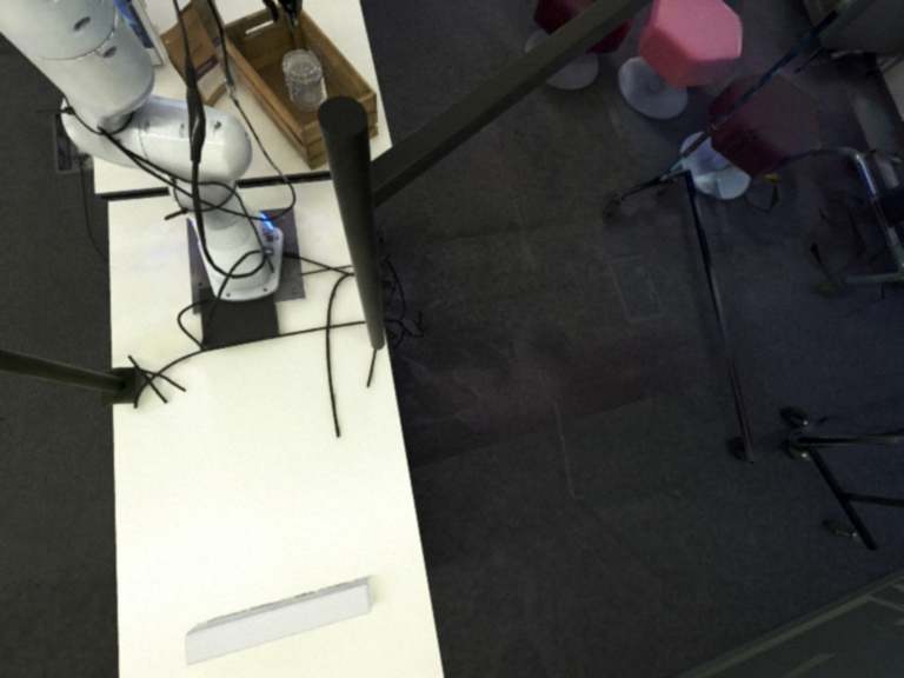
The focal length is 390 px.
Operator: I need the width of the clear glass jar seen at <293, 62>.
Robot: Around 0.3 ft.
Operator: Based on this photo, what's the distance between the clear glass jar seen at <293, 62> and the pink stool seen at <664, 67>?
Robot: Around 6.3 ft.
